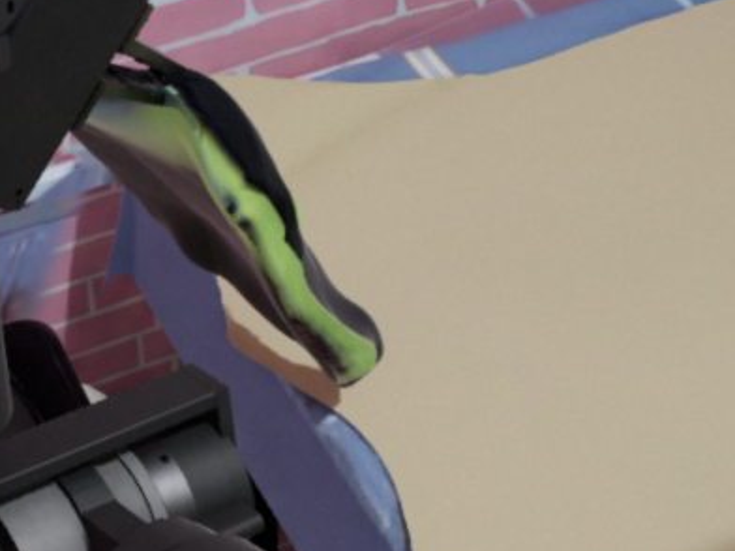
camera to the point at 90,461 distance pls
[A] 0.46 m
[B] 0.19 m
[C] 0.29 m
[D] 0.71 m
Answer: D
camera to the point at 657,44 distance pls
[A] 0.66 m
[B] 0.96 m
[C] 1.38 m
Answer: C
camera to the point at 679,506 distance pls
[A] 1.05 m
[B] 2.08 m
[C] 1.48 m
Answer: A
